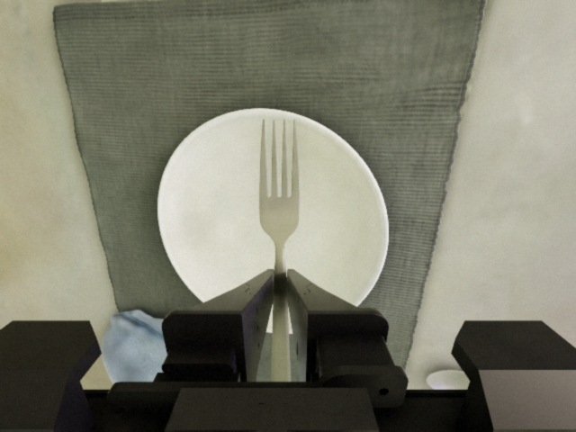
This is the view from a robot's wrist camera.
The camera's distance to the point at (146, 173) is greater than its distance to the silver fork at (283, 221) by 9 cm.
The point at (566, 381) lies at roughly 7 cm from the camera.
Of the point at (425, 362) and the point at (532, 171), the more remote from the camera is the point at (425, 362).
From where the picture was taken, the point at (74, 351) is about 8 cm away.
The z-distance from the camera to the point at (68, 67) is 23 cm.
In this image, the depth of the point at (191, 41) is roughly 21 cm.
The silver fork at (283, 221) and the point at (146, 173) are 16 cm apart.
